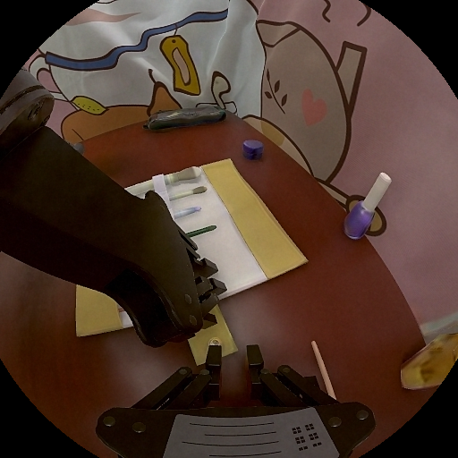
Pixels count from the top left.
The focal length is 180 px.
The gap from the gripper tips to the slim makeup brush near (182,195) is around 175 mm.
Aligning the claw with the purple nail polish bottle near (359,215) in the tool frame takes 138 mm right and 96 mm up.
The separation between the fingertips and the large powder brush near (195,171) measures 210 mm.
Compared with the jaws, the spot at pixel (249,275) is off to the right.
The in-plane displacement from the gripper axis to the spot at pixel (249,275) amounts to 14 mm right and 41 mm up.
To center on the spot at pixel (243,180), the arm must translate right.
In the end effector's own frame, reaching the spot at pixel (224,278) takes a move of 6 mm left, 39 mm up and 53 mm forward.
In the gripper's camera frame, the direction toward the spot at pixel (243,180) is up.
